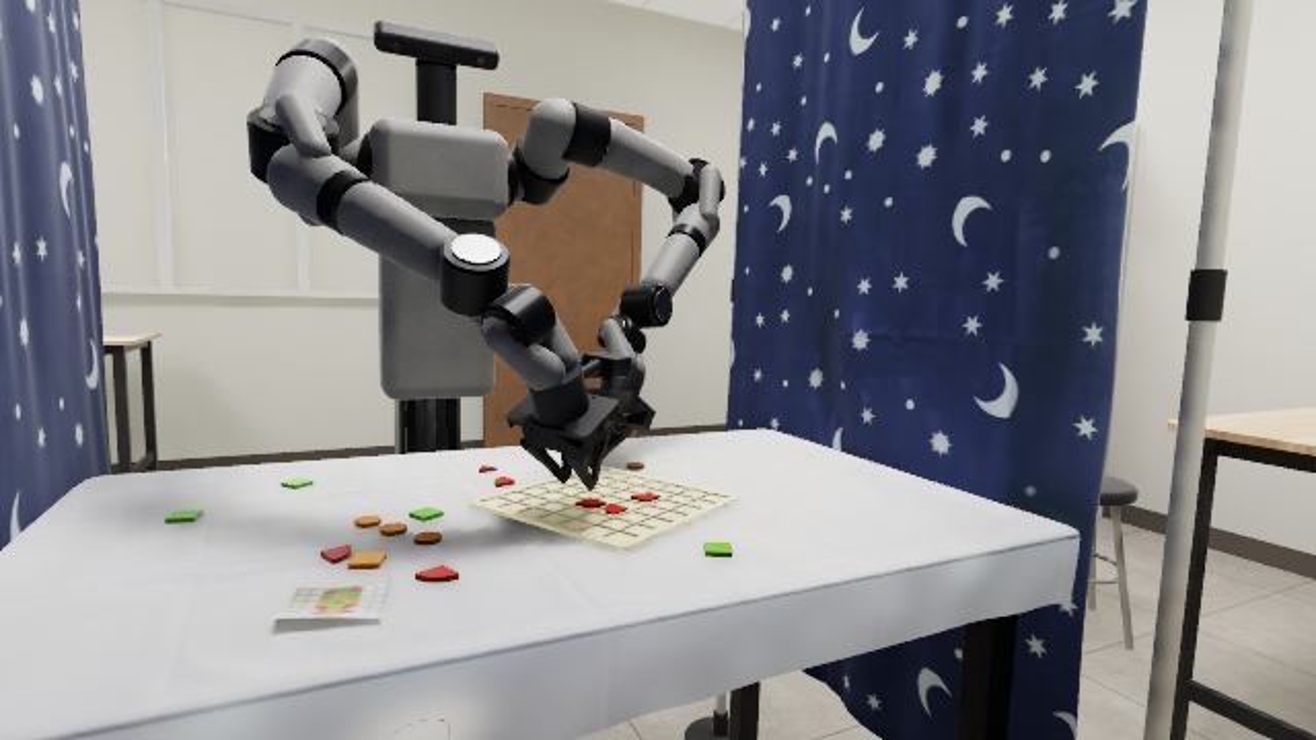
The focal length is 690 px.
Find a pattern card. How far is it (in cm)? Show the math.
Position in the image: (313, 605)
Edges: (290, 599), (388, 599)
Apparent span = 388 − 290 = 98 px
True span ≈ 7.3 cm
Distance from the camera = focal length × true span ÷ apparent span = 690 × 7.3 ÷ 98 = 51.4 cm
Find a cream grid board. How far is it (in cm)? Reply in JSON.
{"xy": [630, 529], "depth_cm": 69.6}
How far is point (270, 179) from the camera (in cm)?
68.4
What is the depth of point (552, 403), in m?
0.668
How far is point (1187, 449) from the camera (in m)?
0.683
